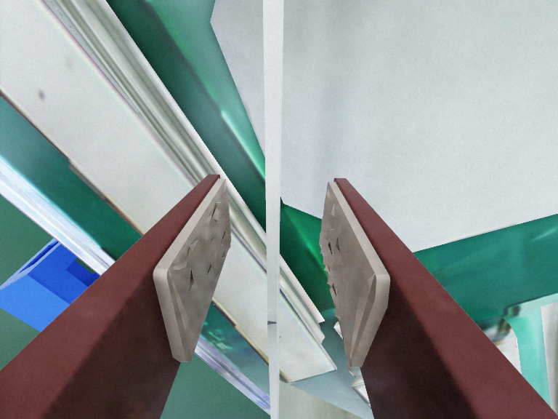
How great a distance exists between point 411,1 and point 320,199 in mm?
148

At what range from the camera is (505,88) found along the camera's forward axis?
170 millimetres

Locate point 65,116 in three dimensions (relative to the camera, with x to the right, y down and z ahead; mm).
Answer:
(-118, -52, 126)

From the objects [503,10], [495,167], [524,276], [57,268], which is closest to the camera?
[503,10]

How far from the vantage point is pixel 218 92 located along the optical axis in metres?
0.175

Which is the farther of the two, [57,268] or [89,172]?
[57,268]

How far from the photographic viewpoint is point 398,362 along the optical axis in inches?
1.16

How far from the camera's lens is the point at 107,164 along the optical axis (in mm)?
139

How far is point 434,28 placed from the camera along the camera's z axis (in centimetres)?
15.4

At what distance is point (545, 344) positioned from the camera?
1.044 ft

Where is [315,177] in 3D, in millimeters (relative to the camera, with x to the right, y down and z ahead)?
(33, -29, 203)

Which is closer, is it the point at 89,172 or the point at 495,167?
the point at 89,172

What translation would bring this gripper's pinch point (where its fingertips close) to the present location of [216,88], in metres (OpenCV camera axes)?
(-0.047, -0.093, 0.102)

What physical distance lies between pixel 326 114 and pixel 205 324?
0.953ft

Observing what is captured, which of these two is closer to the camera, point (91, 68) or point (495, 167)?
point (91, 68)

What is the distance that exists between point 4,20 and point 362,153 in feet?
0.725

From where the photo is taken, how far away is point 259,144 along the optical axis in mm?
193

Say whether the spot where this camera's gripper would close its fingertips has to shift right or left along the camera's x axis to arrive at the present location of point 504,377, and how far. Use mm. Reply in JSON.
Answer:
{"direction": "right", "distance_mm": 21}

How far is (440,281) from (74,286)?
130.3 cm

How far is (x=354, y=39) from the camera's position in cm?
15.6

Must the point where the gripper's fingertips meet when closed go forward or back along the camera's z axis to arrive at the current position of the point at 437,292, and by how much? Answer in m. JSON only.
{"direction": "back", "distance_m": 0.042}

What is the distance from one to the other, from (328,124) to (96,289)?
183 mm

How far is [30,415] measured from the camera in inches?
0.68

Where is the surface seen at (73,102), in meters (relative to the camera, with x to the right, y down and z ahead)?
(-0.111, -0.057, 0.123)

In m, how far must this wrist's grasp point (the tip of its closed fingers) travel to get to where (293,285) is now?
0.207

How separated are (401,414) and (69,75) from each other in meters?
0.178

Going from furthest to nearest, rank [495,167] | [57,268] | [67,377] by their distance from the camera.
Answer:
[57,268]
[495,167]
[67,377]
